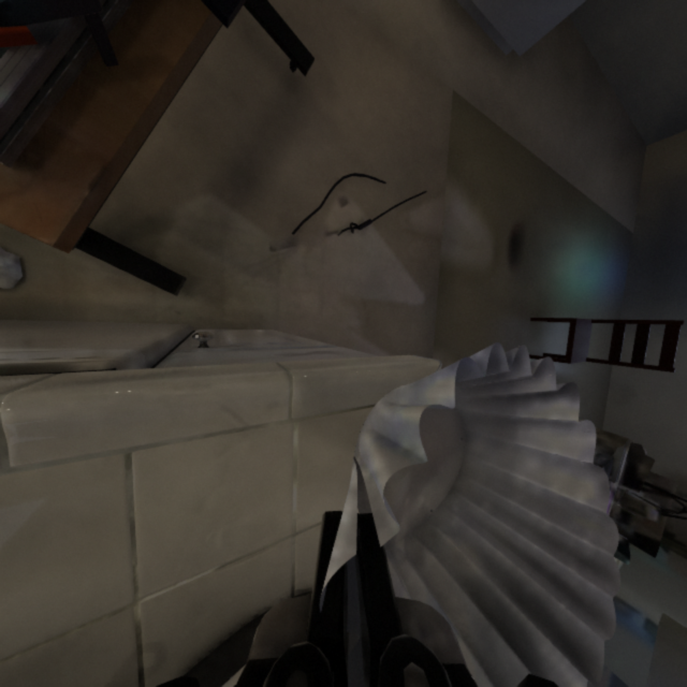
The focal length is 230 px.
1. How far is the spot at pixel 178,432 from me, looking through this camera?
16.0 cm
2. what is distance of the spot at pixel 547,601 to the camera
9.9 cm
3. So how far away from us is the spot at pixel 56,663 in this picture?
14.2 cm
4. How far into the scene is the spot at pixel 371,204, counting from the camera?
126.5 cm
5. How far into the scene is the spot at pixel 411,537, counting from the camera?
12.8 cm
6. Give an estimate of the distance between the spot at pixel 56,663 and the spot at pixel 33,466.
12.9 cm
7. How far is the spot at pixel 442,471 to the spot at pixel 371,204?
140.3 cm
